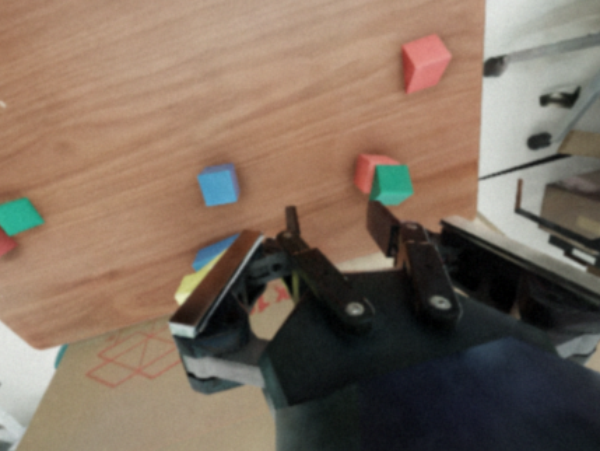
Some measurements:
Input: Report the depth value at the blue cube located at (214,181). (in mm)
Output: 212 mm
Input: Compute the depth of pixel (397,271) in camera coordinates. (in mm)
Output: 103 mm
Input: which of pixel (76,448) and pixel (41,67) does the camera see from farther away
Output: pixel (76,448)
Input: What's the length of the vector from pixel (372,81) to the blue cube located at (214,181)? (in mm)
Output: 166 mm
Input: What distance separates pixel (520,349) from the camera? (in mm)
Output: 42 mm
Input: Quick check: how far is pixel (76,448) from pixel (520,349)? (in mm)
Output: 400 mm
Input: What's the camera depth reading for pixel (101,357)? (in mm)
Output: 317 mm
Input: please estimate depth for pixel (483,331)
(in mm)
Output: 76 mm
